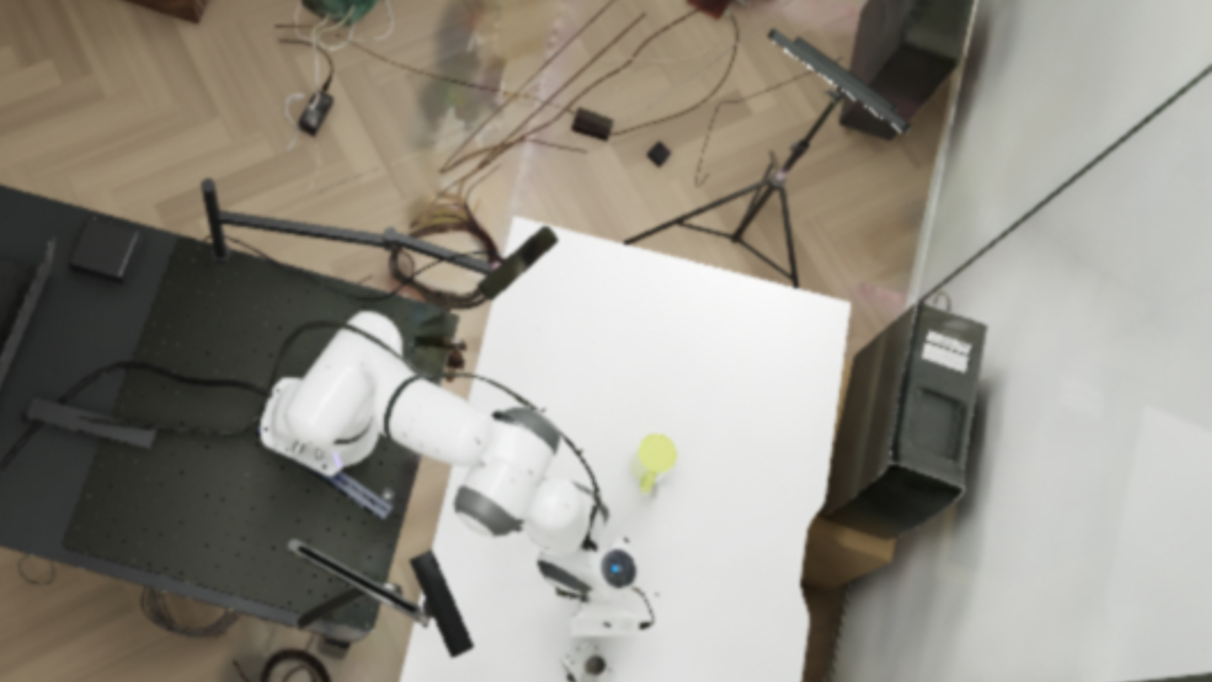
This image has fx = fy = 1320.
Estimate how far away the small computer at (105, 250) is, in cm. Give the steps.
Real size ≈ 12.3 cm
Endpoints: (75, 242), (134, 259)
Size in pixels = √((134 − 75)² + (259 − 242)²) = 61 px
Depth = focal length × real size / size in pixels = 1320 × 12.3 / 61 = 266.2 cm
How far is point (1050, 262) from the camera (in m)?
2.925
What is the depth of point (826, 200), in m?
3.945
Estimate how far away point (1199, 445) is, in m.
2.111
